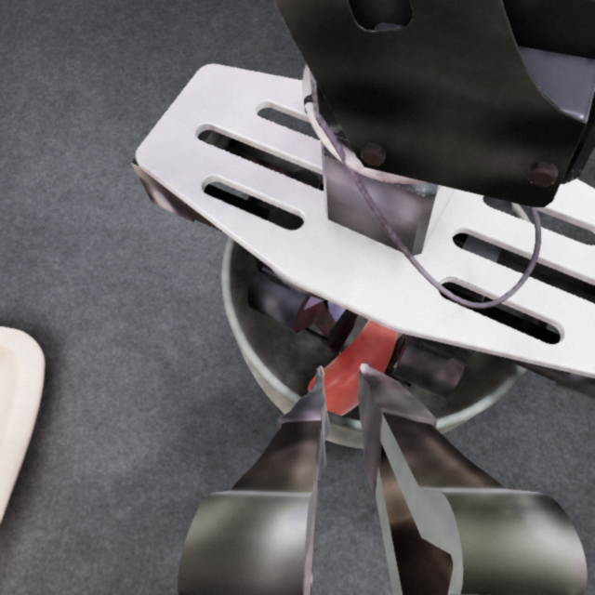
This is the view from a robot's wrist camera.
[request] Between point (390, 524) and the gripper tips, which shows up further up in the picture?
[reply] The gripper tips
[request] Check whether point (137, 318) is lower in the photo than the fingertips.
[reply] No
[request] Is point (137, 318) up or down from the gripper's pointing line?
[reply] Down
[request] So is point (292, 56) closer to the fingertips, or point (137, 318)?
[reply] Point (137, 318)
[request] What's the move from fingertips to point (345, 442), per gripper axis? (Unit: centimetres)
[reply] 0.4 cm right; 3.7 cm down; 2.2 cm forward
